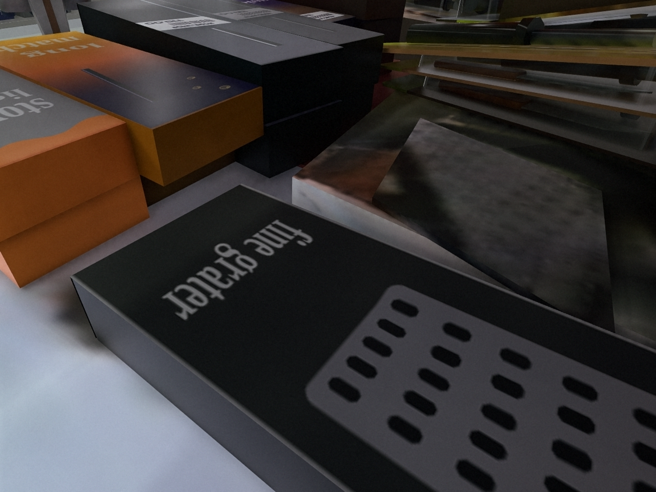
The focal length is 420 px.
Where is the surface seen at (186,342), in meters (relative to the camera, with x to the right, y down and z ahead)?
(-0.040, 0.027, 0.120)

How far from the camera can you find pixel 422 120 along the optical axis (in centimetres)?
24.8

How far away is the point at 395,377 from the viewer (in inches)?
4.53

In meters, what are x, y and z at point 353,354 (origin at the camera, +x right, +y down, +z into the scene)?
(0.007, 0.031, 0.120)

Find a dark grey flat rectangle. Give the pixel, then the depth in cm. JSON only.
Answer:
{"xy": [510, 214], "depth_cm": 18.3}

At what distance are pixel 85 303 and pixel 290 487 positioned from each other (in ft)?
0.294

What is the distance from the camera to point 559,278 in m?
0.156

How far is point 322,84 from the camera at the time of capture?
0.261 meters

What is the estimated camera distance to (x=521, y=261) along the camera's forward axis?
16.2 centimetres

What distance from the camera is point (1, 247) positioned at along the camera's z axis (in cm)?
16.2

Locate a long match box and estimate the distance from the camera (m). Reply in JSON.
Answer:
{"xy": [171, 104], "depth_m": 0.198}

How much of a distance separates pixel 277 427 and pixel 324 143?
21.5 centimetres

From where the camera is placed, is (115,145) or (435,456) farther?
(115,145)

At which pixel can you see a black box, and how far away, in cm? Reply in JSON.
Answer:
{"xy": [365, 48], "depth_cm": 28.6}

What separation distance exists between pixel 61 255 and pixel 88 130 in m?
0.056

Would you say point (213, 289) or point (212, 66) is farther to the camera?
point (212, 66)

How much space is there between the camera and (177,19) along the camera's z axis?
0.288 meters

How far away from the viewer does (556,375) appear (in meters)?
0.119

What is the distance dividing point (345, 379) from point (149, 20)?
0.281 m

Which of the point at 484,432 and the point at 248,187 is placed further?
the point at 248,187
